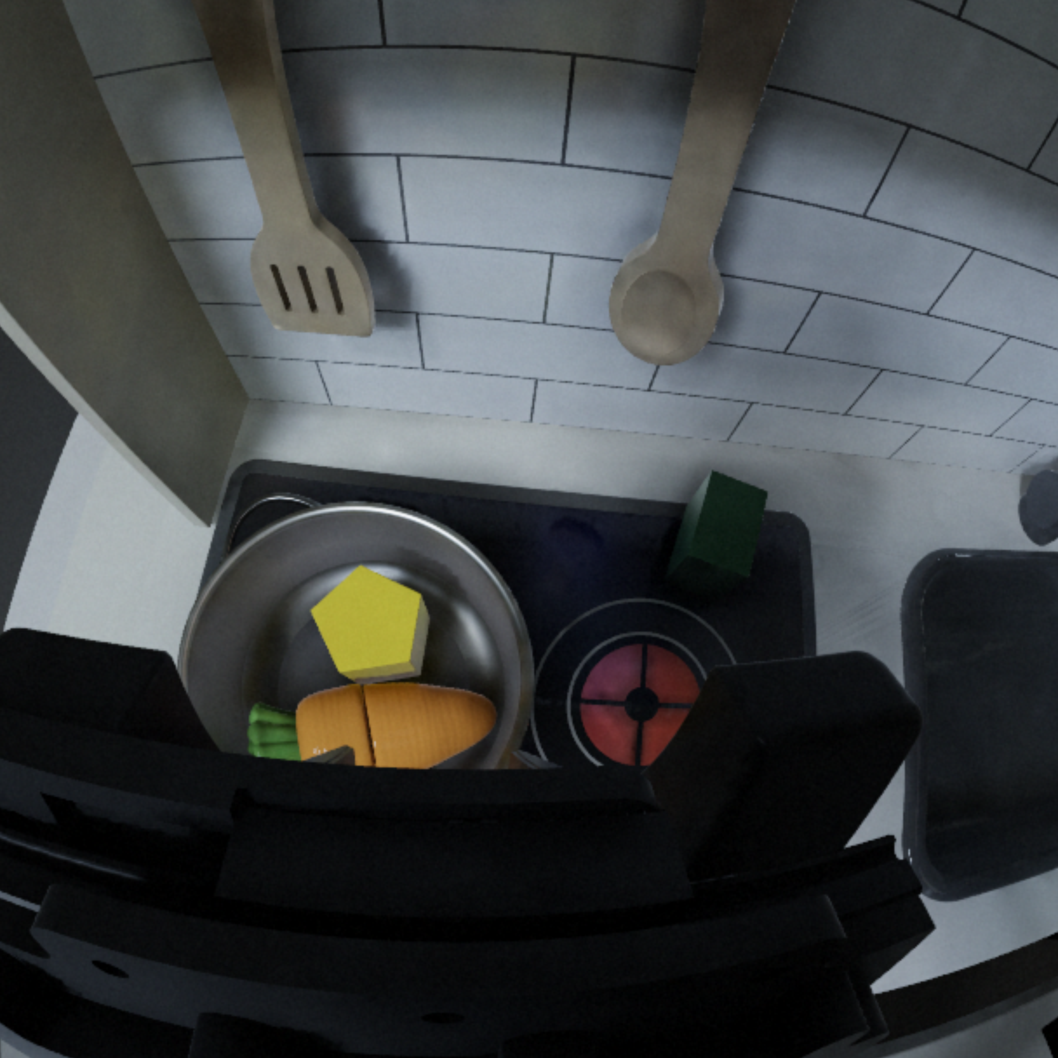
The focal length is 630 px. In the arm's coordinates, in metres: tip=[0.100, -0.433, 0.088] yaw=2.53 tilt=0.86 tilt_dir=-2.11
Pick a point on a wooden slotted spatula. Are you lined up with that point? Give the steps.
Wooden slotted spatula: pixel (237, 13)
Going straight down, the gripper lands at: (448, 760)
Offset right in the image ≈ -0.042 m
Offset up in the image ≈ 0.143 m
Image right, in the arm's axes = (cos(yaw), sin(yaw)) = (cos(2.53), sin(2.53)) = (-0.819, 0.574)
Image up, in the arm's axes = (-sin(yaw), cos(yaw)) = (-0.574, -0.819)
Move = offset right × image right + offset up × image up = -0.042 × (-0.819, 0.574) + 0.143 × (-0.574, -0.819) = (-0.048, -0.141) m
Goal = tip + move = (0.100, -0.433) + (-0.048, -0.141) = (0.052, -0.574) m
Distance to move = √((-0.048)² + (-0.141)²) = 0.149 m
Lined up (within 0.02 m)? 0.149 ≥ 0.02, so no
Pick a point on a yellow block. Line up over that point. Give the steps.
Yellow block: pixel (352, 622)
Going straight down, the gripper lands at: (448, 760)
Offset right in the image ≈ -0.032 m
Offset up in the image ≈ 0.047 m
Image right, in the arm's axes = (cos(yaw), sin(yaw)) = (cos(2.53), sin(2.53)) = (-0.819, 0.574)
Image up, in the arm's axes = (-sin(yaw), cos(yaw)) = (-0.574, -0.819)
Move = offset right × image right + offset up × image up = -0.032 × (-0.819, 0.574) + 0.047 × (-0.574, -0.819) = (-0.001, -0.057) m
Goal = tip + move = (0.100, -0.433) + (-0.001, -0.057) = (0.099, -0.490) m
Distance to move = √((-0.001)² + (-0.057)²) = 0.057 m
Lined up already (within 0.02 m)? 0.057 ≥ 0.02, so no
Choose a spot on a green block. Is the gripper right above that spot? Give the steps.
Green block: pixel (712, 568)
Going straight down, the gripper lands at: (448, 760)
Offset right in the image ≈ 0.102 m
Offset up in the image ≈ 0.068 m
Image right, in the arm's axes = (cos(yaw), sin(yaw)) = (cos(2.53), sin(2.53)) = (-0.819, 0.574)
Image up, in the arm's axes = (-sin(yaw), cos(yaw)) = (-0.574, -0.819)
Move = offset right × image right + offset up × image up = 0.102 × (-0.819, 0.574) + 0.068 × (-0.574, -0.819) = (-0.123, 0.003) m
Goal = tip + move = (0.100, -0.433) + (-0.123, 0.003) = (-0.023, -0.430) m
Distance to move = √((-0.123)² + 0.003²) = 0.123 m
Lined up (within 0.02 m)? 0.123 ≥ 0.02, so no
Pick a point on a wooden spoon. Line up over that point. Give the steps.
Wooden spoon: pixel (742, 42)
Going straight down, the gripper lands at: (448, 760)
Offset right in the image ≈ 0.069 m
Offset up in the image ≈ 0.128 m
Image right, in the arm's axes = (cos(yaw), sin(yaw)) = (cos(2.53), sin(2.53)) = (-0.819, 0.574)
Image up, in the arm's axes = (-sin(yaw), cos(yaw)) = (-0.574, -0.819)
Move = offset right × image right + offset up × image up = 0.069 × (-0.819, 0.574) + 0.128 × (-0.574, -0.819) = (-0.130, -0.065) m
Goal = tip + move = (0.100, -0.433) + (-0.130, -0.065) = (-0.030, -0.498) m
Distance to move = √((-0.130)² + (-0.065)²) = 0.145 m
Lined up already (within 0.02 m)? 0.145 ≥ 0.02, so no
